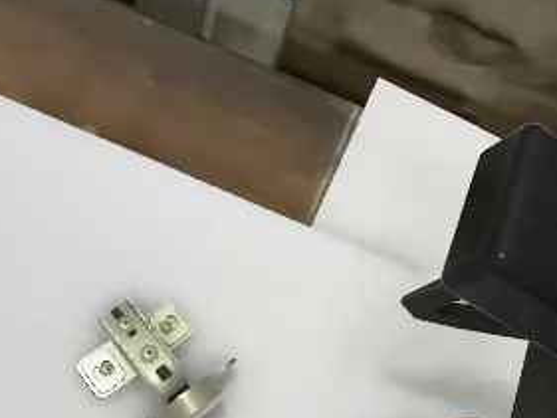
**If I'm looking through this camera, how far away is the metal hinge located at (139, 357)?**
33.6 centimetres

**Could you check if pixel (22, 175) is closer to the camera than 80 centimetres?**
yes

**Looking at this photo, what's the depth of pixel (219, 218)?**
39.1 centimetres

**How far is it from the metal hinge located at (139, 357) over to pixel (22, 175)?**
11.5 centimetres

**Distance of pixel (226, 315) from the lens?**
36.9 centimetres

**For this image, determine the depth of pixel (8, 331).**
34.6 centimetres

